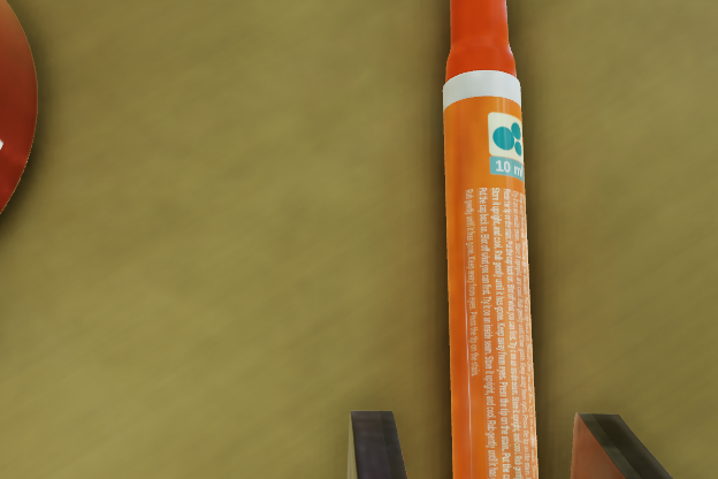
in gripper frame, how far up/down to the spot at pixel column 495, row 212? up: 0.040 m
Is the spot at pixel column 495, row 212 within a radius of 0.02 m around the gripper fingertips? nope
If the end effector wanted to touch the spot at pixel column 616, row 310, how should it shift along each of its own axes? right: 0.035 m, up: 0.018 m, forward: 0.035 m
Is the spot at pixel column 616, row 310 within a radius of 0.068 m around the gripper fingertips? yep
